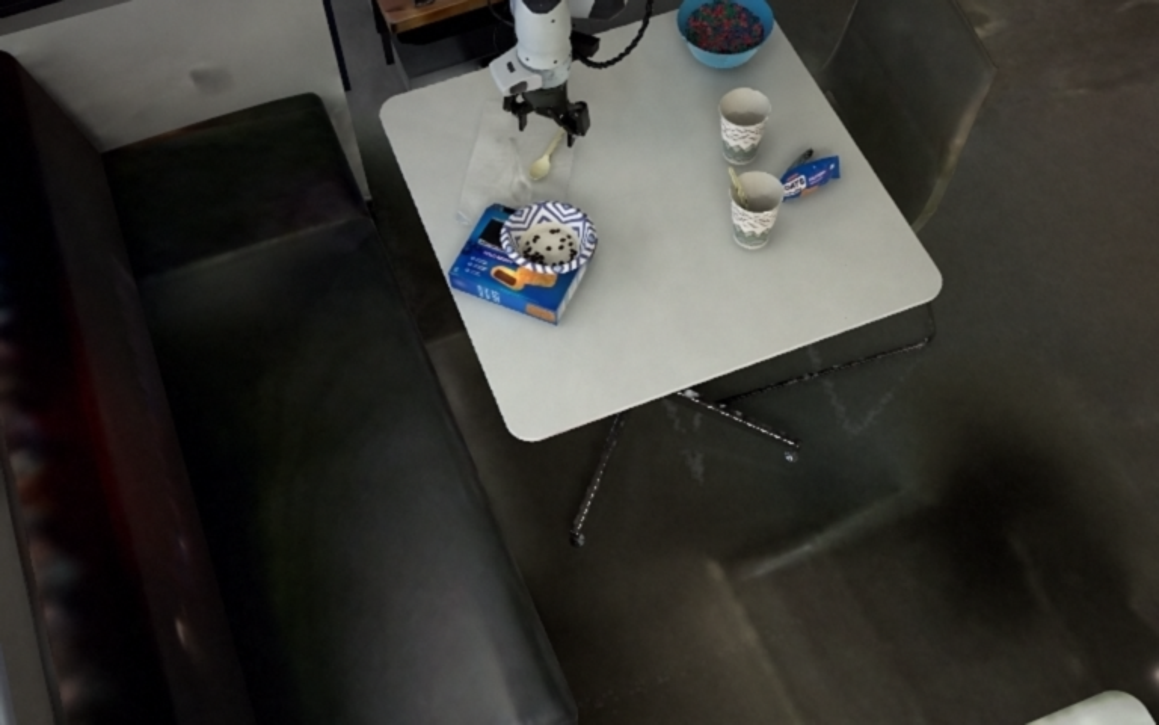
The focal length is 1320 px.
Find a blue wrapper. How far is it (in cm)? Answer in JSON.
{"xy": [799, 171], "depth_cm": 224.4}
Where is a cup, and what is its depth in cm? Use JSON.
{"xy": [761, 218], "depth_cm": 213.0}
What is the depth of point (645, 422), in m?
2.902
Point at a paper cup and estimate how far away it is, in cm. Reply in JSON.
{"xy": [741, 111], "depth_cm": 229.0}
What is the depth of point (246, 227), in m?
2.582
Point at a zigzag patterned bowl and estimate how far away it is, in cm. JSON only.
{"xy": [562, 215], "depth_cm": 218.4}
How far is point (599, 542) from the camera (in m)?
2.756
